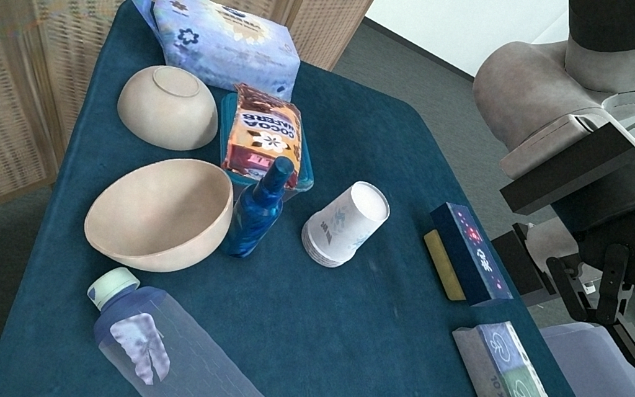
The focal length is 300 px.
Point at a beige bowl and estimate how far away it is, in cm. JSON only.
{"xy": [183, 216], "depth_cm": 31.1}
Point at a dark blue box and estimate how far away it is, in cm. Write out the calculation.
Pixel: (479, 262)
Edges: (442, 204), (493, 305)
Size in pixels = √((493 - 442)² + (305 - 204)²) = 113 px
Actual size ≈ 16.5 cm
Distance = focal length × actual size / size in pixels = 300 × 16.5 / 113 = 43.8 cm
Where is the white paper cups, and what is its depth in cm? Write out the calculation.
Pixel: (335, 244)
Edges: (311, 257), (378, 189)
Size in pixels = √((378 - 311)² + (257 - 189)²) = 95 px
Actual size ≈ 11.8 cm
Distance = focal length × actual size / size in pixels = 300 × 11.8 / 95 = 37.3 cm
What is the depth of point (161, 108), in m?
0.335
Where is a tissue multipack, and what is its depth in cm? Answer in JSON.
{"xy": [491, 343], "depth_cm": 38.4}
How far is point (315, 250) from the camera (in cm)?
36.5
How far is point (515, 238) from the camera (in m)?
0.694
